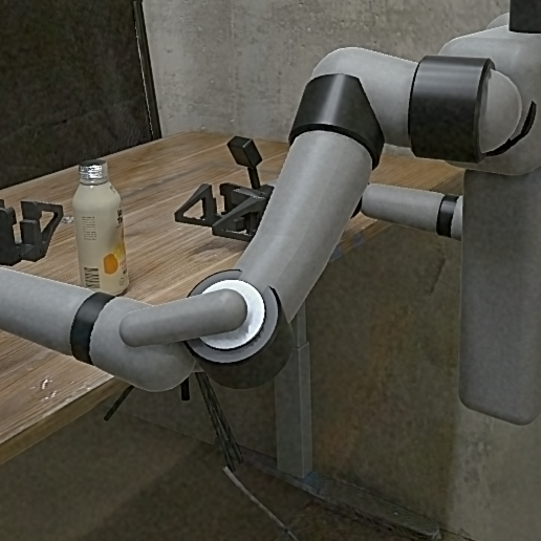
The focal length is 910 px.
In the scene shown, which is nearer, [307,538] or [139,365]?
[139,365]

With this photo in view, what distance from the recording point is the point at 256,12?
1.988 meters

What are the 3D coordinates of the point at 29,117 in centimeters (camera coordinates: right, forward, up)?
(-49.6, 184.5, 31.4)

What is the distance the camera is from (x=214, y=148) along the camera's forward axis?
202.1cm

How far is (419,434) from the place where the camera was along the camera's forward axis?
2.093 meters

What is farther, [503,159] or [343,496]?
[343,496]

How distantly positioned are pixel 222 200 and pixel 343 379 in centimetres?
69.5

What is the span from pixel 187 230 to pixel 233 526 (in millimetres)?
952

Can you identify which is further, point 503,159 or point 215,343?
point 503,159

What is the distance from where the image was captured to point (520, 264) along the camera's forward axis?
92.0 cm

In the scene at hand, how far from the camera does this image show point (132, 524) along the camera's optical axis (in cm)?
220.2

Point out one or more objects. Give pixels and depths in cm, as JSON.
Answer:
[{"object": "bottle", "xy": [104, 229], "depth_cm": 120.8}]

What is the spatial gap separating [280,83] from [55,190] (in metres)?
0.574

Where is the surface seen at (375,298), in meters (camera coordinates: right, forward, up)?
(0.235, 2.045, -0.061)

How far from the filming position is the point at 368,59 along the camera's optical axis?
2.740 feet

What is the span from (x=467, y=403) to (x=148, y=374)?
41.2cm

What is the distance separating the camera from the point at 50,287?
81.2 centimetres

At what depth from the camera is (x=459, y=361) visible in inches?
39.89
